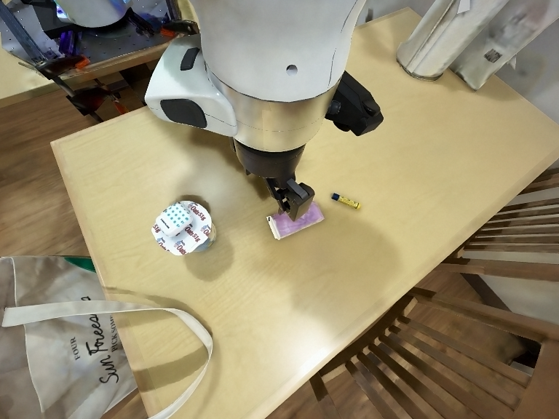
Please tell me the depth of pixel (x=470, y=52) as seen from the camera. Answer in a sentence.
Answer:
The camera is 57.8 cm from pixel (x=470, y=52).
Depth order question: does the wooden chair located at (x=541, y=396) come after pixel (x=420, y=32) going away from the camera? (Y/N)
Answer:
N
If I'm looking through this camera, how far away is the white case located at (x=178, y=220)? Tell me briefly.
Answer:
Depth: 31.1 cm.
